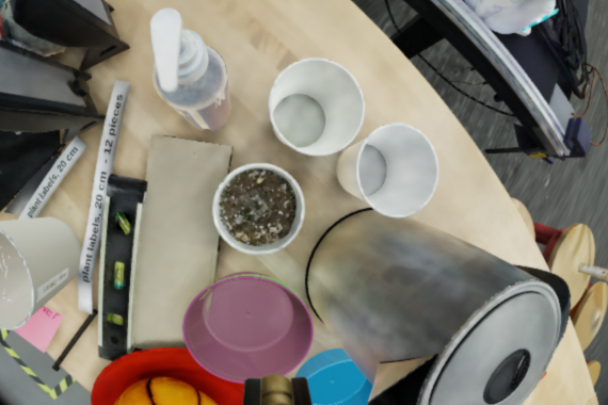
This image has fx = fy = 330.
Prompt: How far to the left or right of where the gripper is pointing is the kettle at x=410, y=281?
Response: right: 8.6 centimetres

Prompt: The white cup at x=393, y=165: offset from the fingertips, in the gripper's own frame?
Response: right: 12.9 centimetres, up: 9.0 centimetres and forward: 21.3 centimetres

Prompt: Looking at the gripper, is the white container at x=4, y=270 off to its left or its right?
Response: left

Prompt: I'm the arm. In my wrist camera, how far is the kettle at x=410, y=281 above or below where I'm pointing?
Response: up: 2.2 centimetres

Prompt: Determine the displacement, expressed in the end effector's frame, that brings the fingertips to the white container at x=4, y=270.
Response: left: 28.4 centimetres, down: 1.9 centimetres and forward: 14.0 centimetres

